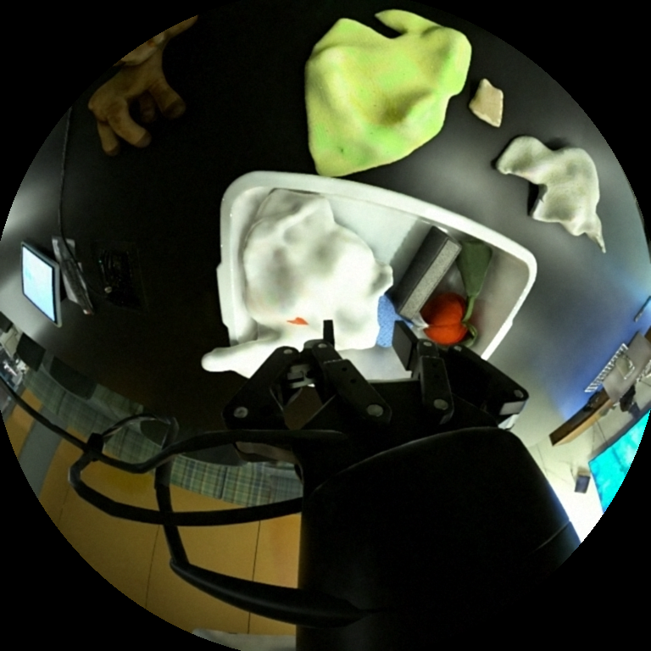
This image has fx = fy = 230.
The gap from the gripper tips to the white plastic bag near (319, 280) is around 83mm.
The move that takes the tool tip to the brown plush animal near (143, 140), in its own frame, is 272mm left, 234mm up and 101mm forward.
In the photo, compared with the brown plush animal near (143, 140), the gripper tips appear lower.
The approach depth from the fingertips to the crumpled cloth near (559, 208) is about 80mm.
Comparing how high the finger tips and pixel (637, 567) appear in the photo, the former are higher.
